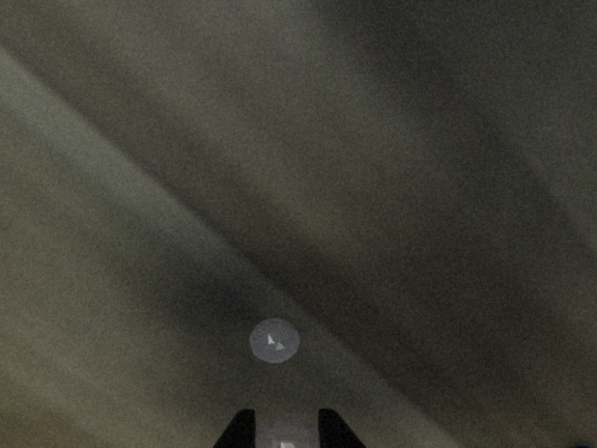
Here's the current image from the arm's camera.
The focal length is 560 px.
Input: Tell me how far into the scene the clear gemstone located at x=272, y=343 sits, measured from the camera. A rough figure will do.
Output: 5 inches.
Input: Estimate how far from the lens the spot at pixel x=428, y=177 is. A rough figure will do.
Output: 5 inches.
Input: What is the distance between the camera and the spot at pixel x=545, y=40? A rough figure will do.
Output: 4 inches.
Input: Measure the straight-line distance from the spot at pixel x=428, y=177 to the clear gemstone located at x=272, y=343. A rough figure will do.
Output: 2 inches.
